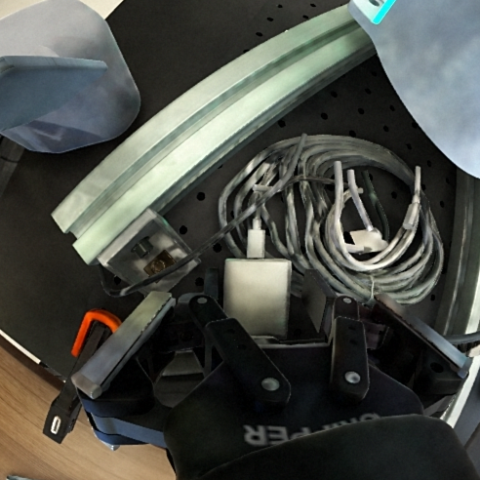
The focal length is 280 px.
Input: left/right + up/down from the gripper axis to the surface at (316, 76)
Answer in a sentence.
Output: To center the surface at (316, 76) on the tool axis, the gripper moves 0.034 m right and 0.128 m up.
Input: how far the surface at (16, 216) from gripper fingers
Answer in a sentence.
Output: The surface at (16, 216) sits 0.199 m from the gripper's fingertips.
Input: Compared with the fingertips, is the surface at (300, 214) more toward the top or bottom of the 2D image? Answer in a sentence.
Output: The surface at (300, 214) is nearer the top of the 2D image than the fingertips.
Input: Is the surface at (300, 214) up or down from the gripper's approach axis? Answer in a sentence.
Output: In the tool frame, the vertical direction toward the surface at (300, 214) is up.
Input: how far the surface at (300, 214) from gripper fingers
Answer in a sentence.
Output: The surface at (300, 214) sits 0.054 m from the gripper's fingertips.
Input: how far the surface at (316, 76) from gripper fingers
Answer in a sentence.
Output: The surface at (316, 76) sits 0.135 m from the gripper's fingertips.
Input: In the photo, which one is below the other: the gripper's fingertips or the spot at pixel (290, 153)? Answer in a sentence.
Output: In the photo, the gripper's fingertips are below the spot at pixel (290, 153).
